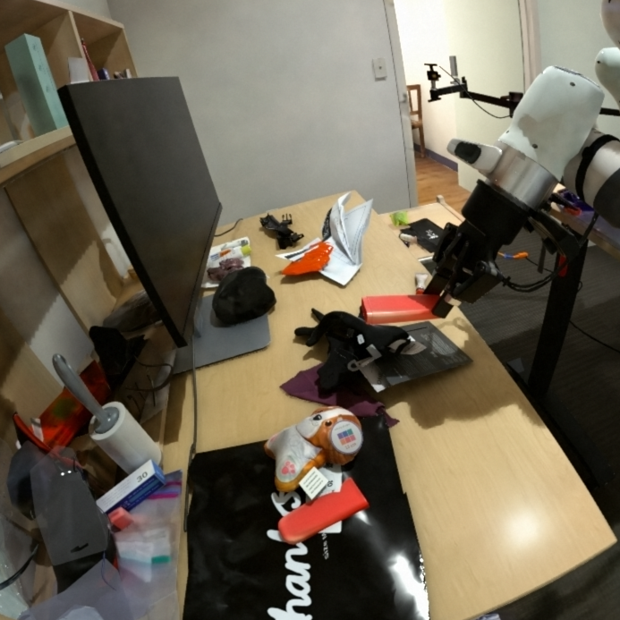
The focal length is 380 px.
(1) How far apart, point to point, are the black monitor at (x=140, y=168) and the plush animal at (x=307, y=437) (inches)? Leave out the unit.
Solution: 15.9
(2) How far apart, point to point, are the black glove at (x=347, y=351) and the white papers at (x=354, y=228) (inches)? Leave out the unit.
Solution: 16.8
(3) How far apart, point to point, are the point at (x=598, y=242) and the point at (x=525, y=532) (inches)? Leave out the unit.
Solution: 27.2
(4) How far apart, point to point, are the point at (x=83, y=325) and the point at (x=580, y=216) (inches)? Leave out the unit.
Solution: 48.3
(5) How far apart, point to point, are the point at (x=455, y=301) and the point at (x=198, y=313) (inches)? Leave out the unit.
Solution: 21.3
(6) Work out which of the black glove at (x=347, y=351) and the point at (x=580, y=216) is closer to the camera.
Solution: black glove at (x=347, y=351)
